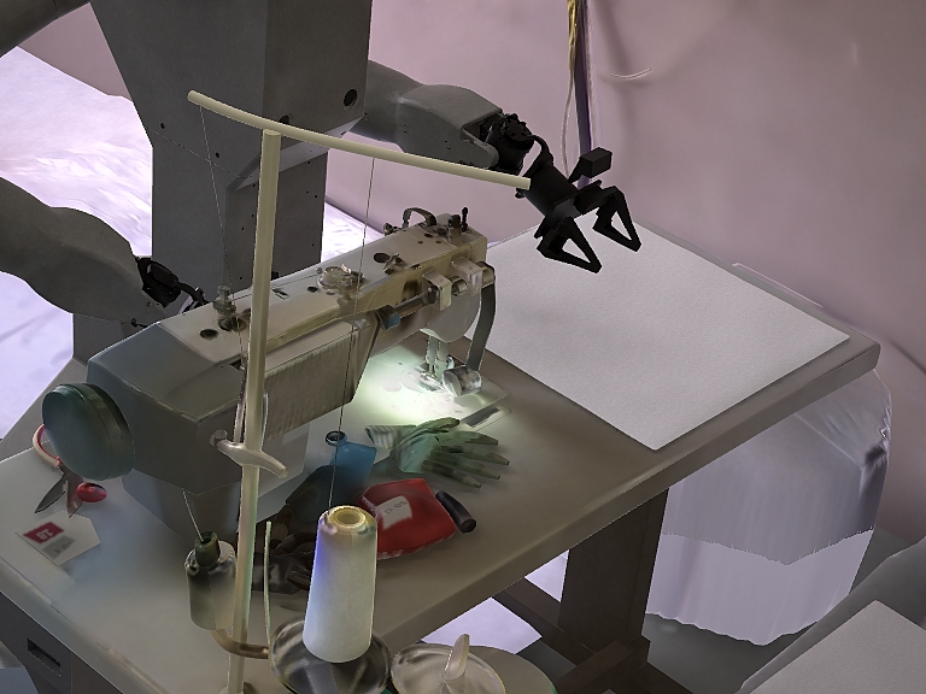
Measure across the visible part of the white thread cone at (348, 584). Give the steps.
Actual span: about 6.3 cm
Opposite edges: (311, 581), (374, 587)
Apparent span = sqrt((374 - 311)^2 + (587 - 581)^2) = 63 px
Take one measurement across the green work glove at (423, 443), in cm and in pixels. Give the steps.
Actual span: about 18.6 cm
Opposite edges: (364, 429), (508, 463)
Apparent span = sqrt((508 - 364)^2 + (463 - 429)^2) = 148 px
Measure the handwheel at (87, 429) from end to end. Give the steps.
Actual span: about 11.1 cm
Opposite edges: (75, 383), (101, 480)
Apparent span = sqrt((101 - 75)^2 + (480 - 383)^2) = 100 px
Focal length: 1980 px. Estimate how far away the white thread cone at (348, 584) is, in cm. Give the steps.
Depth = focal length * actual span / apparent span = 1980 * 6.3 / 63 = 198.0 cm
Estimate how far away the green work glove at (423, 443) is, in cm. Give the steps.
Depth = focal length * actual span / apparent span = 1980 * 18.6 / 148 = 248.8 cm
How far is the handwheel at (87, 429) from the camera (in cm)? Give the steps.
Depth = focal length * actual span / apparent span = 1980 * 11.1 / 100 = 219.8 cm
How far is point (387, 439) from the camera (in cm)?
245.0
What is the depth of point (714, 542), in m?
3.226
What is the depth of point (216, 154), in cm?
253.5
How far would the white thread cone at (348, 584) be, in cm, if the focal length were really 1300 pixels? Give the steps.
Depth = focal length * actual span / apparent span = 1300 * 6.3 / 63 = 130.0 cm
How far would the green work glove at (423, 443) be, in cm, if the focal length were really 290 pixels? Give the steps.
Depth = focal length * actual span / apparent span = 290 * 18.6 / 148 = 36.4 cm
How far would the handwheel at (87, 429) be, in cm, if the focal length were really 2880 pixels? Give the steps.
Depth = focal length * actual span / apparent span = 2880 * 11.1 / 100 = 319.7 cm
